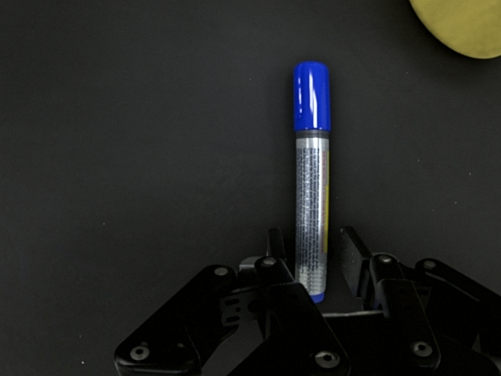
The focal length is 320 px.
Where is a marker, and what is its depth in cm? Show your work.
Pixel: (316, 237)
Edges: (296, 216), (328, 216)
Span in the image = 328 - 296 = 32 px
Actual span: about 1.6 cm
Depth = focal length * actual span / span in the image = 320 * 1.6 / 32 = 16.0 cm
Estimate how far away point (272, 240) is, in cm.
15.0
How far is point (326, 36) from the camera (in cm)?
16.2
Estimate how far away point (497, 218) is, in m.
0.180
